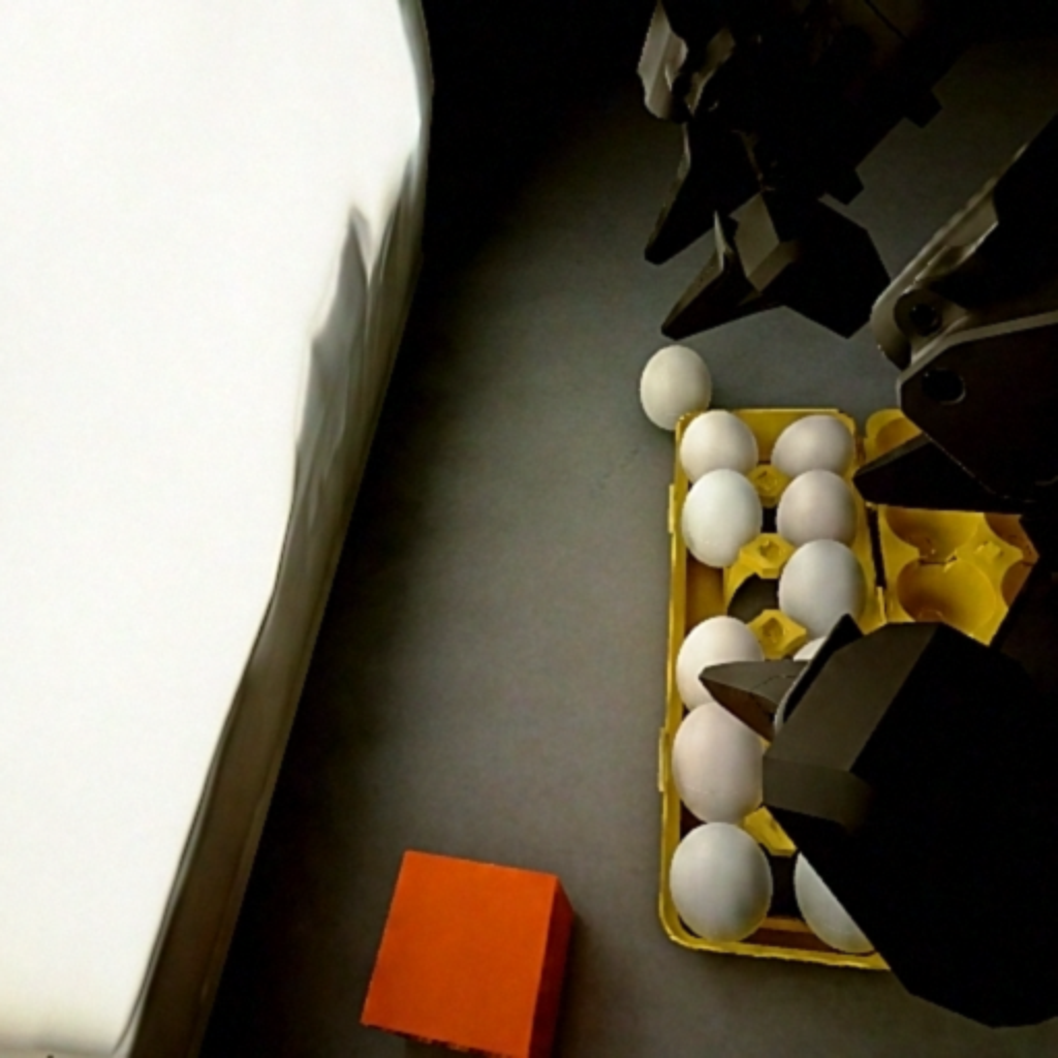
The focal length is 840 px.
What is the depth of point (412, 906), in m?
0.311
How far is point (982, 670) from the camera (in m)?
0.135
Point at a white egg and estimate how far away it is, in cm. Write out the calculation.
Location: (728, 866)
Edges: (721, 822), (721, 941)
Apparent size = 941 - 822 = 119 px
Physical size ≈ 4.4 cm
Depth = focal length × physical size / apparent size = 840 × 4.4 / 119 = 31.1 cm
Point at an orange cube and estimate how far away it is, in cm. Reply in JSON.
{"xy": [455, 982], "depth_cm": 29.4}
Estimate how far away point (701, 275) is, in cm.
39.1
